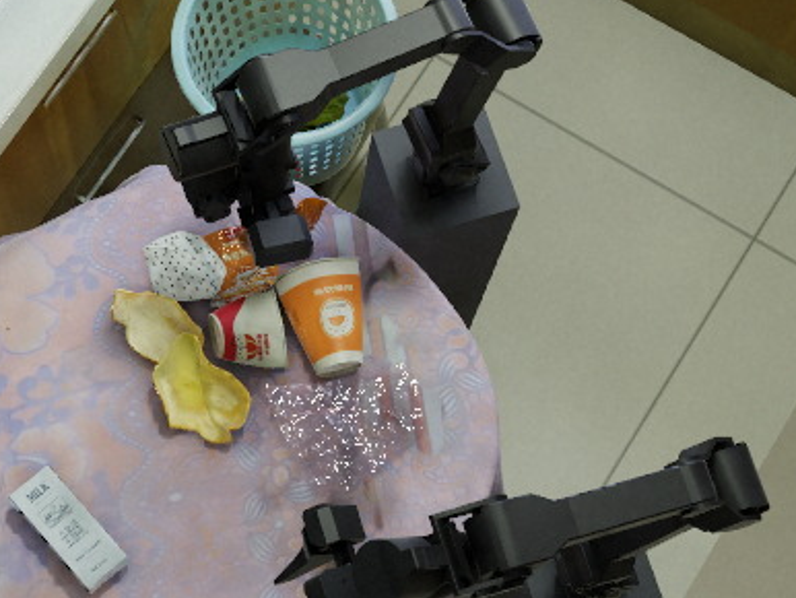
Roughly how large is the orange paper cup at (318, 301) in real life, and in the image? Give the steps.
Physical size ≈ 13.4 cm
Opposite edges: (317, 260), (322, 376)
Apparent size = √((322 − 317)² + (376 − 260)²) = 116 px
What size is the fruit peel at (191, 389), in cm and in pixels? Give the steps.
Physical size ≈ 11.4 cm
Opposite edges: (162, 359), (230, 430)
Apparent size = √((230 − 162)² + (430 − 359)²) = 98 px
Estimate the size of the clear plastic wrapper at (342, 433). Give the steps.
Physical size ≈ 15.4 cm
Opposite edges: (289, 443), (422, 420)
Apparent size = √((422 − 289)² + (443 − 420)²) = 135 px
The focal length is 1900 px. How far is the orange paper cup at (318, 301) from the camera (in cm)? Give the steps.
Distance from the camera = focal length × physical size / apparent size = 1900 × 13.4 / 116 = 219.5 cm
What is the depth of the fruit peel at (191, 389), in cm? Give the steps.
Distance from the camera = focal length × physical size / apparent size = 1900 × 11.4 / 98 = 221.0 cm
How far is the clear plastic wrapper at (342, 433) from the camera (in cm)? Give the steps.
Distance from the camera = focal length × physical size / apparent size = 1900 × 15.4 / 135 = 216.7 cm
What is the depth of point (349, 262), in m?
2.17
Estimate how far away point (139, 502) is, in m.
2.13
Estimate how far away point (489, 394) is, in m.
2.18
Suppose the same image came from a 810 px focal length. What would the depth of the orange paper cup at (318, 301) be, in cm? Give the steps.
Distance from the camera = focal length × physical size / apparent size = 810 × 13.4 / 116 = 93.6 cm
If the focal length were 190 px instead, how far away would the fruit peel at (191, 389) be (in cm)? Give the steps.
Distance from the camera = focal length × physical size / apparent size = 190 × 11.4 / 98 = 22.1 cm
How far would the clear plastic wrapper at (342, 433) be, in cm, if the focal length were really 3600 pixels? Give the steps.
Distance from the camera = focal length × physical size / apparent size = 3600 × 15.4 / 135 = 410.7 cm
